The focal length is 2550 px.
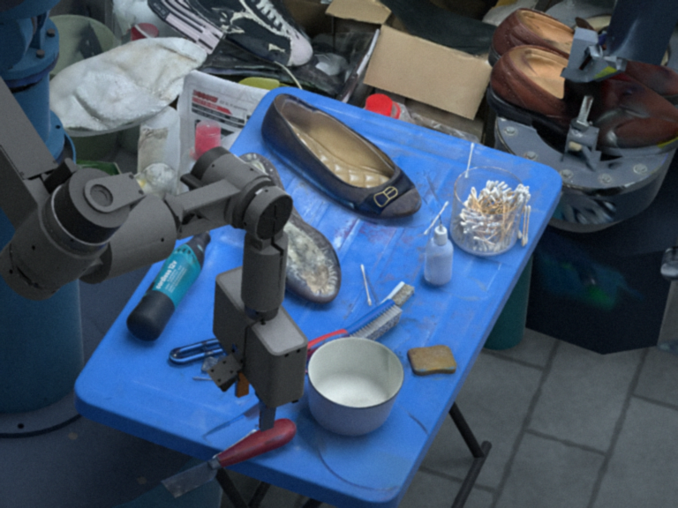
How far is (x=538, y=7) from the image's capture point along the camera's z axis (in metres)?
3.951

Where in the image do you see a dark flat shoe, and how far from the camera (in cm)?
(313,146), 332.6 cm

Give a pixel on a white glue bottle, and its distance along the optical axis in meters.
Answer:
(442,273), 3.149 meters

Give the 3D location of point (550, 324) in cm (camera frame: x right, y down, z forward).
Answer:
(31.6, 10.6, 380.9)

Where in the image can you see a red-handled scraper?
[181, 481]

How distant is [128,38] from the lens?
4025 millimetres

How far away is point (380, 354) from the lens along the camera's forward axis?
3005mm

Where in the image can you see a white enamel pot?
(344, 370)

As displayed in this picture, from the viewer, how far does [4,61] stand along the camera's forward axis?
2.875 metres

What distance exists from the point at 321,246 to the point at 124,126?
2.254 feet

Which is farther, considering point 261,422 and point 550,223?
point 550,223

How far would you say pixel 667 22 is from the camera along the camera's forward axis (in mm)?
3500

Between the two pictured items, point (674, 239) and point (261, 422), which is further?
point (674, 239)

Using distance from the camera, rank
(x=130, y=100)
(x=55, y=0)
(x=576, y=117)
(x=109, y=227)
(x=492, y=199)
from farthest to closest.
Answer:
(x=130, y=100) → (x=576, y=117) → (x=492, y=199) → (x=55, y=0) → (x=109, y=227)

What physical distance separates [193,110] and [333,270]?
29.03 inches

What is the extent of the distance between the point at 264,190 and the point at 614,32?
0.982m

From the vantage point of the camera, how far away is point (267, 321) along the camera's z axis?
2730 millimetres

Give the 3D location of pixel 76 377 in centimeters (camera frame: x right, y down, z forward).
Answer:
(-34.0, 16.0, 329.8)

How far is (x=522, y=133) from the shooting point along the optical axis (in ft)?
11.688

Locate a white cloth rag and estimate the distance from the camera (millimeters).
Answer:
(85,94), 3703 millimeters

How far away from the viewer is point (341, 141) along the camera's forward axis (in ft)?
10.827

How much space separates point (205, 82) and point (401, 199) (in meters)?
0.618
